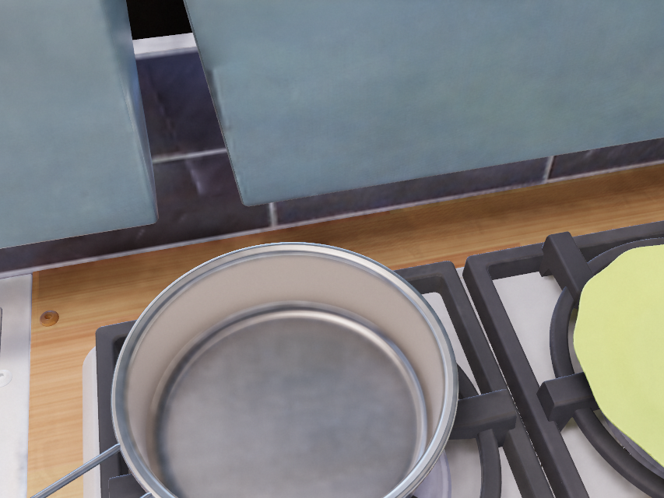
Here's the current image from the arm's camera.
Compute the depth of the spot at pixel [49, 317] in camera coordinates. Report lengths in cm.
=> Roughly 30.6 cm.
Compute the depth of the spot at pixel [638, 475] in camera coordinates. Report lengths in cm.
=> Roughly 23.5 cm.
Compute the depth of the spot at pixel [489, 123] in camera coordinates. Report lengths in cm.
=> Roughly 27.3 cm.
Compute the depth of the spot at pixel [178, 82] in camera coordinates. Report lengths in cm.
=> Roughly 27.0 cm.
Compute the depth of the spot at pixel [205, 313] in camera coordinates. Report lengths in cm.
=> Roughly 25.6 cm.
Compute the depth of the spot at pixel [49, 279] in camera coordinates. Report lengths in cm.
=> Roughly 31.9 cm.
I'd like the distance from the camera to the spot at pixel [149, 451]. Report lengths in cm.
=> Roughly 23.2 cm.
